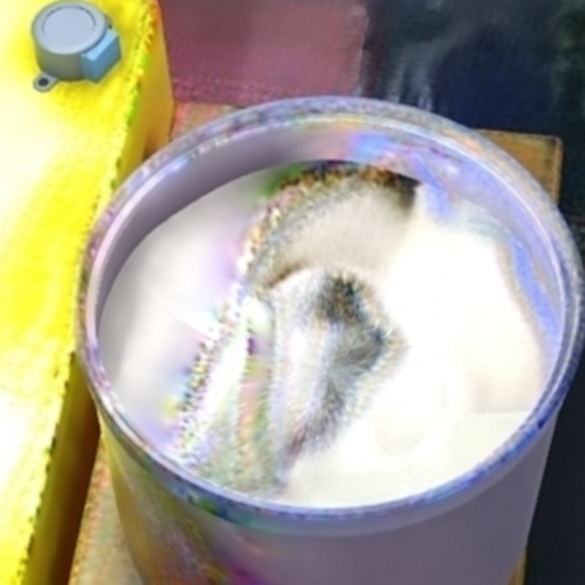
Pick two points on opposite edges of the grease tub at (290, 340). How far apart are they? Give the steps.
Physical span ≈ 12.7 cm
Opposite edges: (75, 340), (584, 340)
Span in pixels = 584 − 75 = 509 px
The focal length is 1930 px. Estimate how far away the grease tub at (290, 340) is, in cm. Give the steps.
Depth = focal length × physical span ÷ span in pixels = 1930 × 12.7 ÷ 509 = 48.2 cm
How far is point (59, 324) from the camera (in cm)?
58.9
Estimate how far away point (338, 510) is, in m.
0.444
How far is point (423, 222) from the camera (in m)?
0.536
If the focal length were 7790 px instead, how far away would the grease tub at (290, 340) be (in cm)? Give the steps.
Depth = focal length × physical span ÷ span in pixels = 7790 × 12.7 ÷ 509 = 194.4 cm
